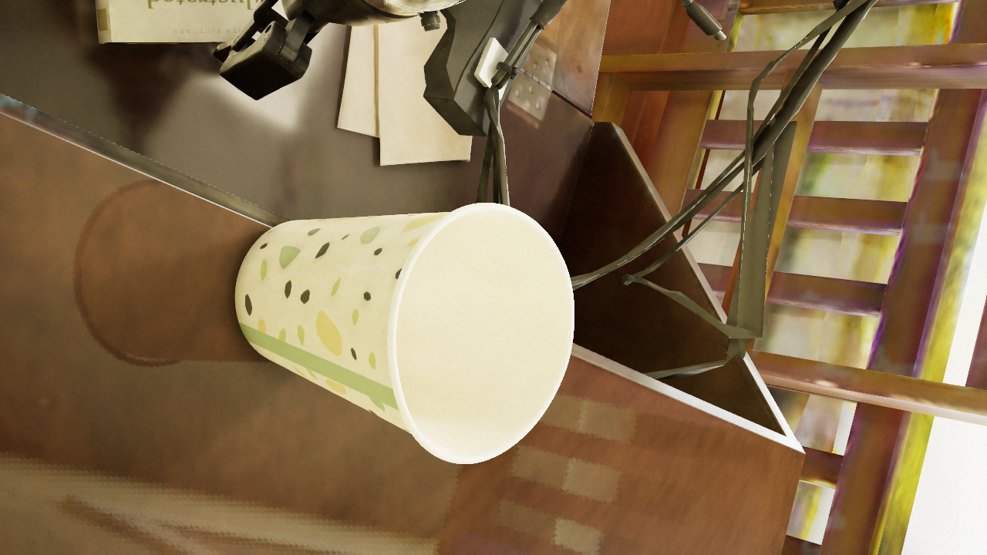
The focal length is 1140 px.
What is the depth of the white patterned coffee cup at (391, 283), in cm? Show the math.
Physical size: about 12.3 cm
Endpoints: (285, 222), (561, 382)
Size in pixels = sqrt((561 - 285)^2 + (382 - 222)^2) = 319 px
Distance = focal length * physical size / size in pixels = 1140 * 12.3 / 319 = 44.0 cm
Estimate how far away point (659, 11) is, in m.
1.70
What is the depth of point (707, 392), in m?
0.82
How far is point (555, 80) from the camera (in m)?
0.94
